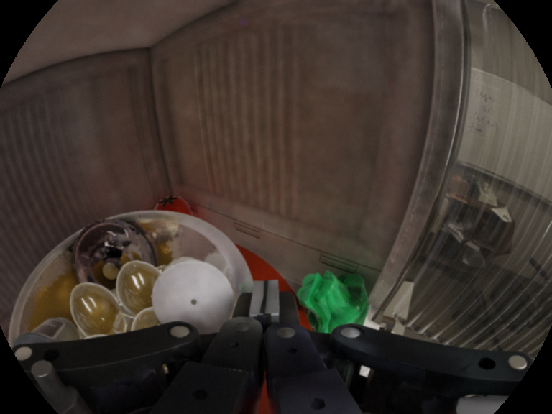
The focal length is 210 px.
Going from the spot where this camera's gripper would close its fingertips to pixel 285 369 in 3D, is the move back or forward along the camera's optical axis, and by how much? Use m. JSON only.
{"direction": "back", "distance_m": 0.061}

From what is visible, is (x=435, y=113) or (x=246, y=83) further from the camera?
(x=246, y=83)

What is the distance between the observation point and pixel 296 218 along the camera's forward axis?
7.08 inches

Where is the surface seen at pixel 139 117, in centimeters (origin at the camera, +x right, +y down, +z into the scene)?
(-16.6, -10.8, 19.6)

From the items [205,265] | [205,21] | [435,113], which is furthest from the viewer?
[205,21]

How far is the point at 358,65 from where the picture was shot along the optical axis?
9.7cm

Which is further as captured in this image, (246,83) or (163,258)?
(163,258)

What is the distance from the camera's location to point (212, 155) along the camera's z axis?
198 millimetres

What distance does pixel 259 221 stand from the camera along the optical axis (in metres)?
0.20

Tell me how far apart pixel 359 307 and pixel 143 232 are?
0.20 metres

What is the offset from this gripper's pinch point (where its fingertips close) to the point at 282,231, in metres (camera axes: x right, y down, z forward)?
(0.010, -0.022, 0.095)

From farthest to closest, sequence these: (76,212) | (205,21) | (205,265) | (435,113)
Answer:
(76,212), (205,21), (205,265), (435,113)

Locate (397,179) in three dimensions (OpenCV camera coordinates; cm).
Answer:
(7.5, -1.7, 11.2)

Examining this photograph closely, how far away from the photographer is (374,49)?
86 mm

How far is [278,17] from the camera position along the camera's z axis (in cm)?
10.0

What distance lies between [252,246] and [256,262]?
3.1cm

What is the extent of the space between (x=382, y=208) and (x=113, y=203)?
28.1 cm

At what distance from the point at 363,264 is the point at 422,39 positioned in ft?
0.54

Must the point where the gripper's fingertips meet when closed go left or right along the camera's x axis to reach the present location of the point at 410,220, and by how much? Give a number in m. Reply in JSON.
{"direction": "right", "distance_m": 0.074}

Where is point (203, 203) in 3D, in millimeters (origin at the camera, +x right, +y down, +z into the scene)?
(-88, -5, 241)

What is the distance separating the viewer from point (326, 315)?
5.53 inches

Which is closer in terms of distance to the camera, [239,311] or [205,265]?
[239,311]

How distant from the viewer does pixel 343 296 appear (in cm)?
14.0

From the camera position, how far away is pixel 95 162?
0.547 ft

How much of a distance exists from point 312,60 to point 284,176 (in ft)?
0.30

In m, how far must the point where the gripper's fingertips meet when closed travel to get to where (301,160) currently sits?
0.10

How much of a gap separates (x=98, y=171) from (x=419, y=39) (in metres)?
0.30
